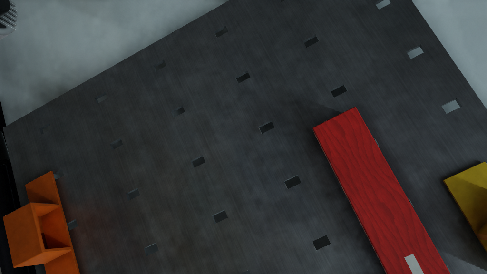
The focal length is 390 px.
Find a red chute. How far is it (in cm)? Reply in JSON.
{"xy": [368, 189], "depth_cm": 25.9}
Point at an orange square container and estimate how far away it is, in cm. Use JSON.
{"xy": [35, 237], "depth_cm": 30.8}
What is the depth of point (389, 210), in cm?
25.3
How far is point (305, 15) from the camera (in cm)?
33.0
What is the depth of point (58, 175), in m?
0.366
